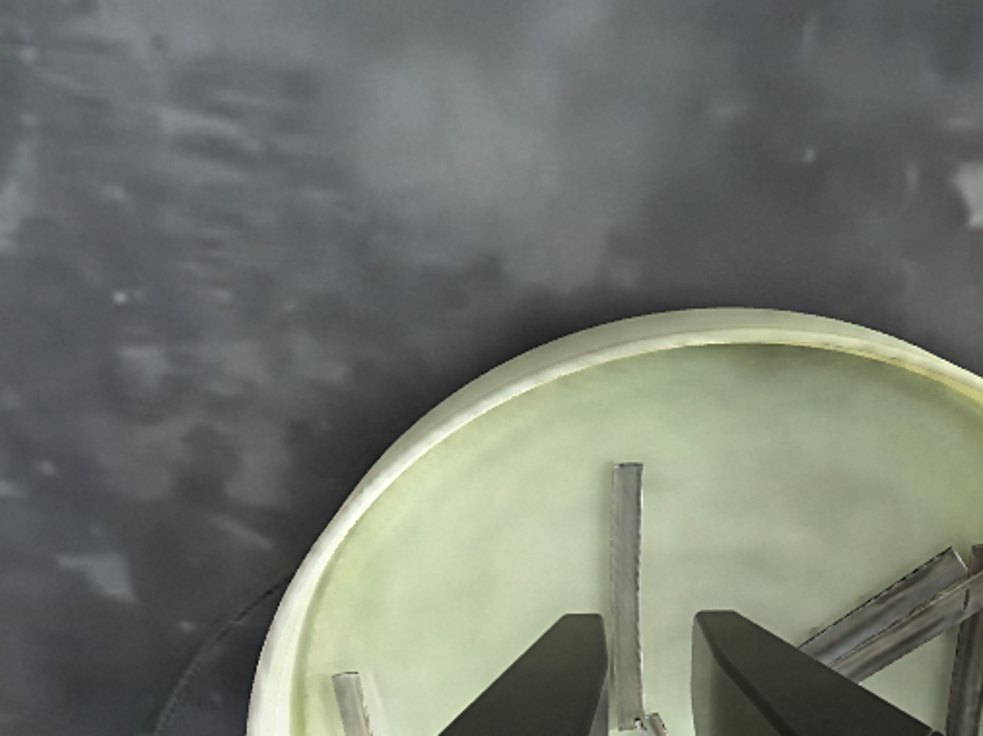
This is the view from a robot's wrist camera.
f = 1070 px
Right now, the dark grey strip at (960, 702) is 0.047 m from the gripper tips.
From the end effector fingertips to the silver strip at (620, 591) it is 0.017 m.
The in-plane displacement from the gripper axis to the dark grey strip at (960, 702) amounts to 0.041 m right and 0.016 m down.
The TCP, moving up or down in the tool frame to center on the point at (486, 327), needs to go 0.031 m up.
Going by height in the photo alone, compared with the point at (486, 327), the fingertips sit lower.
